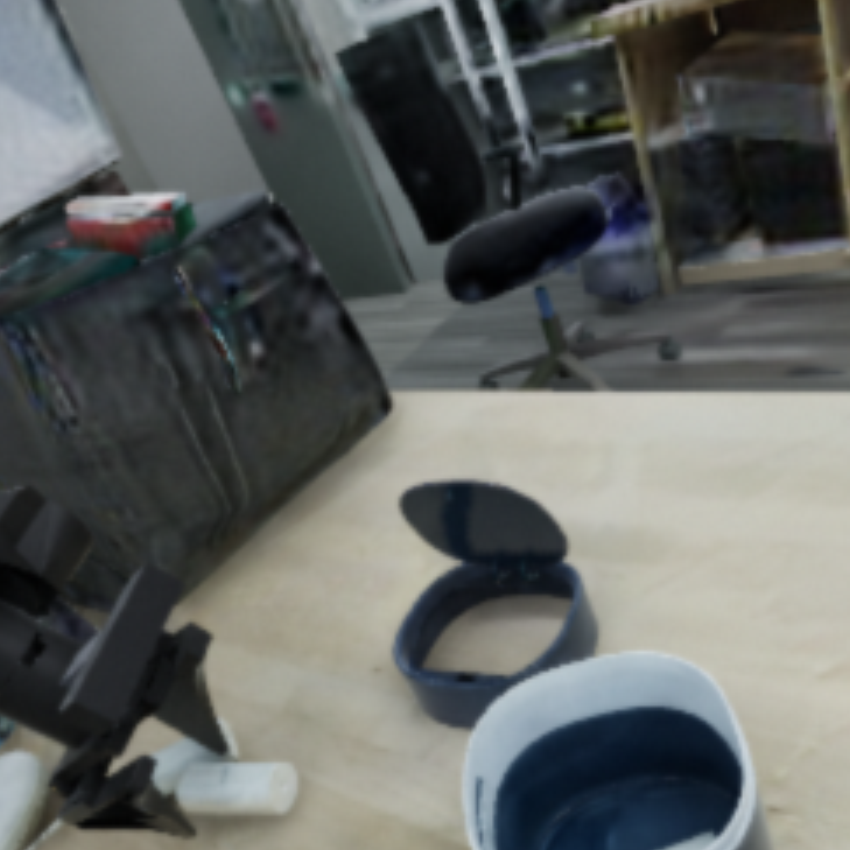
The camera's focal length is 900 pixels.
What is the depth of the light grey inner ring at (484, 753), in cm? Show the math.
Physical span ≈ 13.5 cm
Edges: (465, 817), (747, 746)
Apparent span = sqrt((747 - 465)^2 + (817 - 746)^2) = 291 px
Distance = focal length * physical span / apparent span = 900 * 13.5 / 291 = 41.8 cm
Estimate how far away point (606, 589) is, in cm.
67.1
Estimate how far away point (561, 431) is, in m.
0.88
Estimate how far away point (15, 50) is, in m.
1.09
